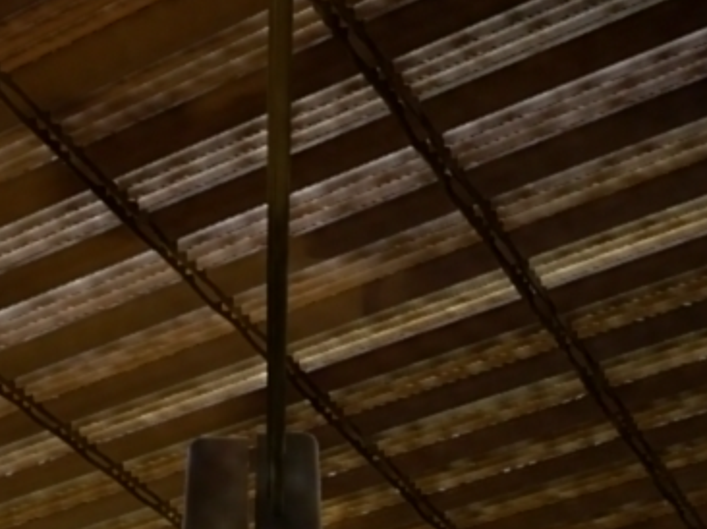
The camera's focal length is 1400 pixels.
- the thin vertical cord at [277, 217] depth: 4.6 in.
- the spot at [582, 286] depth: 10.3 in.
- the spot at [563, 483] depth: 12.5 in.
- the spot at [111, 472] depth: 11.9 in.
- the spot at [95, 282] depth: 9.8 in.
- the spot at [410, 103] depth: 8.6 in.
